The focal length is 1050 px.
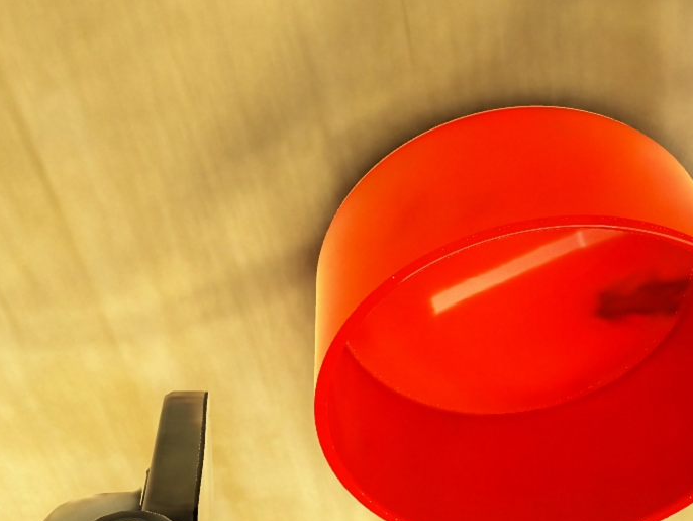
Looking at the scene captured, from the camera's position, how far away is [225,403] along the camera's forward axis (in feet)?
0.70

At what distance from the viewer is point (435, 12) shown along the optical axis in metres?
0.17

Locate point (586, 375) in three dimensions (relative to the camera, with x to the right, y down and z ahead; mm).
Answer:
(47, 23, 209)

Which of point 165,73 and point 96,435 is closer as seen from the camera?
point 165,73

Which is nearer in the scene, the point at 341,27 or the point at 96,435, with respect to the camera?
the point at 341,27

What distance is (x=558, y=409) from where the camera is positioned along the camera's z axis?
0.21 meters

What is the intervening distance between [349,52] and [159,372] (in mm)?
78

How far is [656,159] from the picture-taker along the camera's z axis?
0.555 ft

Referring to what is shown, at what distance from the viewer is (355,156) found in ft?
0.59

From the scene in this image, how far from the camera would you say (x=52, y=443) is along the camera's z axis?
22.0 centimetres

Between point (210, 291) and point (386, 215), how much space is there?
0.05 metres

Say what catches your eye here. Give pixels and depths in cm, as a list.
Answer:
- red measuring cup (605, 341): 20.4 cm

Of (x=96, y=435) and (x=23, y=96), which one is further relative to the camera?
(x=96, y=435)

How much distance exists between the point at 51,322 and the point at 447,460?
0.08 metres

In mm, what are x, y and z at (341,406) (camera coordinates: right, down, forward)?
(-1, 26, 186)

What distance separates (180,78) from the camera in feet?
0.56

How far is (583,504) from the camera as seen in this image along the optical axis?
193mm
